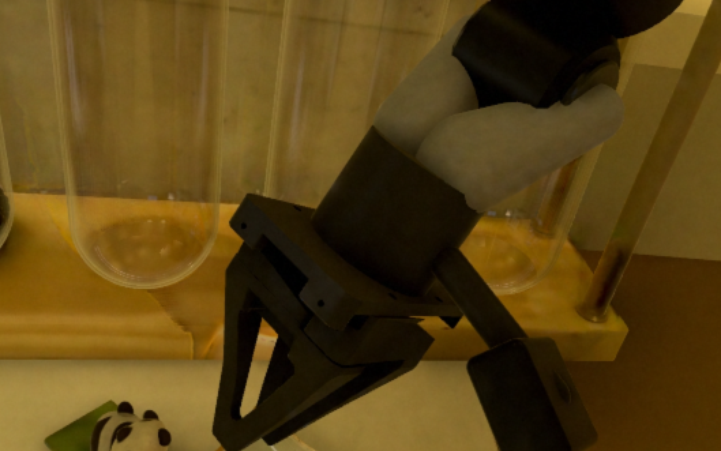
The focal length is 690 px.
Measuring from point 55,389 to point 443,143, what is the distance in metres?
0.320

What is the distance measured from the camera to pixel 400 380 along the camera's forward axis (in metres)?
0.489

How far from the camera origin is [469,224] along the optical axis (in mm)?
263

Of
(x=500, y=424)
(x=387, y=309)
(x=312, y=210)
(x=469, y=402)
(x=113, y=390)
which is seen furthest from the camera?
(x=469, y=402)

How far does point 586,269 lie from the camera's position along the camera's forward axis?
581 millimetres

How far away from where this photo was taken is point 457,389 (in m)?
0.491

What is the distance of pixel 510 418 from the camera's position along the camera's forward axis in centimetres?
22.4

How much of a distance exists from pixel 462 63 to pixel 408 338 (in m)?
0.114

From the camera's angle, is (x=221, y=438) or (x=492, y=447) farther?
(x=492, y=447)

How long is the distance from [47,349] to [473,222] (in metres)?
0.318

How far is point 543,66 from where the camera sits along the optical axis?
0.255 metres

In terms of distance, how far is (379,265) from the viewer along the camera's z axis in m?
0.256

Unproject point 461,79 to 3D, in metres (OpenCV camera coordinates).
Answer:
(0.040, -0.058, 0.272)

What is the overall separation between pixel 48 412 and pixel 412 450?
0.224 m

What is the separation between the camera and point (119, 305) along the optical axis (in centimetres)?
46.3

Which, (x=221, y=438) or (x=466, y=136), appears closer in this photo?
(x=466, y=136)

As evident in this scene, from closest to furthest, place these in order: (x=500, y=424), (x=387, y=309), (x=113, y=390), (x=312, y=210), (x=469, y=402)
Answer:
(x=500, y=424), (x=387, y=309), (x=312, y=210), (x=113, y=390), (x=469, y=402)

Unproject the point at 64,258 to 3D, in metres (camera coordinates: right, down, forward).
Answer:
(-0.208, 0.023, 0.493)

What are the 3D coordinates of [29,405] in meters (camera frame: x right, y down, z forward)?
(-0.201, 0.109, 0.428)

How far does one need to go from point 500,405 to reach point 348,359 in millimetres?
55

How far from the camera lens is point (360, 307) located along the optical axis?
231mm

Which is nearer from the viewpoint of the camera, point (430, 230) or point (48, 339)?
point (430, 230)

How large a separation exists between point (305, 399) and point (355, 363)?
0.025 meters
